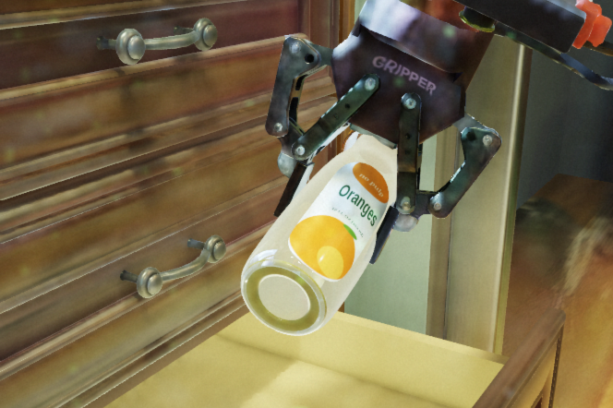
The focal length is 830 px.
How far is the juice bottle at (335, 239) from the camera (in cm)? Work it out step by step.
Real span ≈ 5.7 cm
Endpoints: (288, 206), (368, 263)
Span in the image = √((368 - 288)² + (263 - 206)²) = 98 px
Distance = focal length · real span / span in the image = 830 · 5.7 / 98 = 48.3 cm
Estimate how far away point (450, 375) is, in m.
0.794
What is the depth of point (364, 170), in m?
0.511
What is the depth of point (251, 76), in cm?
67.1
